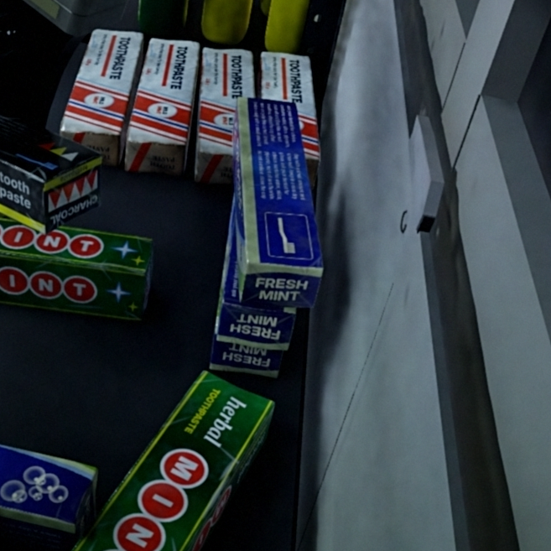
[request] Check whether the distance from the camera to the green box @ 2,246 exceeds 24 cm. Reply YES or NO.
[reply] YES
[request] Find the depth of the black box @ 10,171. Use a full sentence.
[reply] The image puts the black box @ 10,171 at a depth of 45.6 cm.
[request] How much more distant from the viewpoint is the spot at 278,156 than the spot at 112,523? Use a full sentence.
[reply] In this image, the spot at 278,156 is behind the spot at 112,523 by roughly 15.3 cm.
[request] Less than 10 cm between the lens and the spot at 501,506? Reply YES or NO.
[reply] NO
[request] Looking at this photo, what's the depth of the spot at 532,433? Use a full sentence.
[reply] The spot at 532,433 appears at a camera distance of 21.6 cm.
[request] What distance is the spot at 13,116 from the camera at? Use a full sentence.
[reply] From where the picture was taken, the spot at 13,116 is about 50.4 cm away.
